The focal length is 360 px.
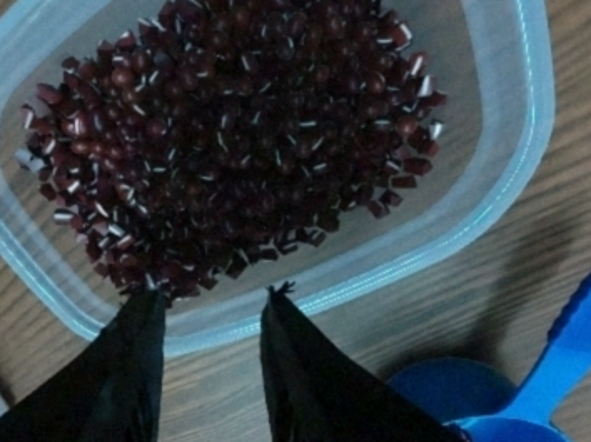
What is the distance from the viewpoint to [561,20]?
0.17 meters

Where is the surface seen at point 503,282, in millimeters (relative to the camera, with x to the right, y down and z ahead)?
(101, 34, 221)

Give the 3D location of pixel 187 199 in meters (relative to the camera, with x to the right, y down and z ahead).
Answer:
(-0.042, -0.008, 0.130)

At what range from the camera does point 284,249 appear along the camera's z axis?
0.452ft

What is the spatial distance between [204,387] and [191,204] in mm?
158

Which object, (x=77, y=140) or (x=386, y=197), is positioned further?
(x=386, y=197)

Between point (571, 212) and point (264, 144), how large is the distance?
15.9cm

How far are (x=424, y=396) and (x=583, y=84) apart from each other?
0.511ft

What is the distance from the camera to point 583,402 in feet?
0.87

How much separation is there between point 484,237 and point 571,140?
52 millimetres

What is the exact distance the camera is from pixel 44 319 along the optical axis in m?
0.19

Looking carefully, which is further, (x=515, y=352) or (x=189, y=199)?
(x=515, y=352)

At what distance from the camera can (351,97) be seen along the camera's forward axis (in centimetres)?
14.3

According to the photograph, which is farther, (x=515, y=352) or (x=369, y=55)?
(x=515, y=352)

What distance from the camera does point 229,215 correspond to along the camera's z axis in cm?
13.0

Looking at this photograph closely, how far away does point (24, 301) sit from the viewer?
18.7 cm

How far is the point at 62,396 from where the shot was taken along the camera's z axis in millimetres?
44
